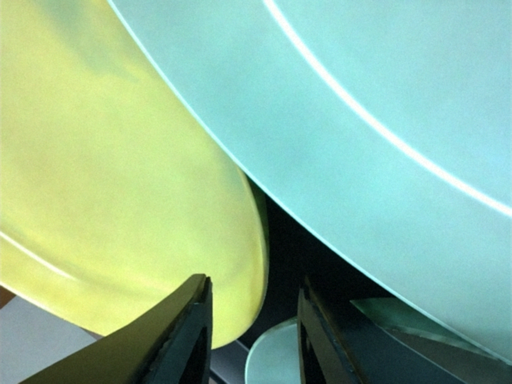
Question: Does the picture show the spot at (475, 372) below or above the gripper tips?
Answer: Below

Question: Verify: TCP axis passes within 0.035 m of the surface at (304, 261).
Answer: Yep

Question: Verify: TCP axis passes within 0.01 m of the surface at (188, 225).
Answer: Nope

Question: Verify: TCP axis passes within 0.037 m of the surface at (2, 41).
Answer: Nope

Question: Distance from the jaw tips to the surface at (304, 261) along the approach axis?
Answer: About 2.3 cm

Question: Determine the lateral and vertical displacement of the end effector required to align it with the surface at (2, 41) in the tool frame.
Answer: Left 6.9 cm and up 5.5 cm

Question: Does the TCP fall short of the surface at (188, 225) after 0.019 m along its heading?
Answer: Yep

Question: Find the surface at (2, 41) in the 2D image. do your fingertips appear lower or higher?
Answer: Lower

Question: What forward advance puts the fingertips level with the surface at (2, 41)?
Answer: About 3.7 cm

